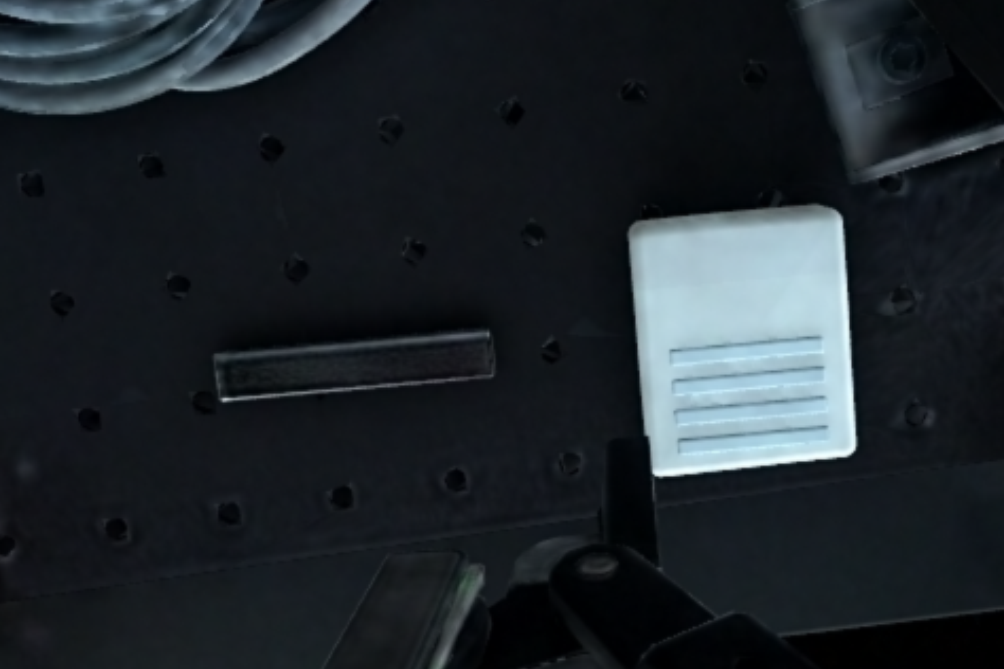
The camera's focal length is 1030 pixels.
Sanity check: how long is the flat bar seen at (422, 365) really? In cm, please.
5.9 centimetres

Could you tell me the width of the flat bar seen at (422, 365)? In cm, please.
1.1 centimetres

